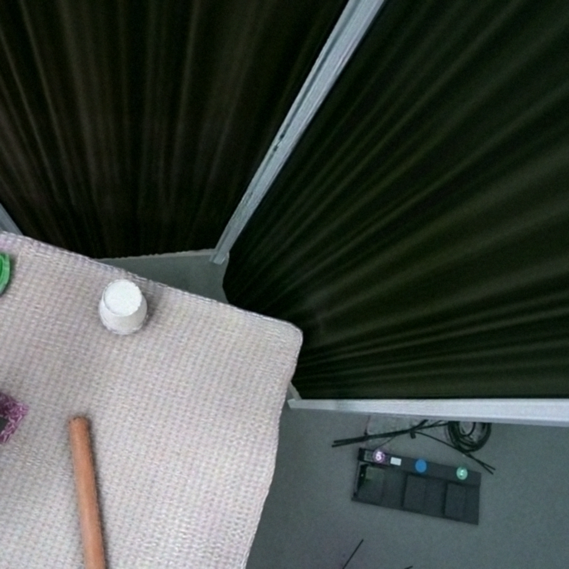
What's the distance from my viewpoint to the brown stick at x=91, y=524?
73.5 centimetres
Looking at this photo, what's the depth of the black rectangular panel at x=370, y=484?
157.9 centimetres
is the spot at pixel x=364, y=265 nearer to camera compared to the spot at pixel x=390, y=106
no
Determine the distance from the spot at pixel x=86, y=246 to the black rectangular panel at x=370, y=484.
105.0 centimetres
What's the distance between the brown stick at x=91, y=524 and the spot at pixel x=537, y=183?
70.0 centimetres
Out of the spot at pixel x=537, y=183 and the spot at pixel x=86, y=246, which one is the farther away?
the spot at pixel x=86, y=246
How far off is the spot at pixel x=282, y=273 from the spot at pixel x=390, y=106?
50.4 centimetres
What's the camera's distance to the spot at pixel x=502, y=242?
45.7 centimetres
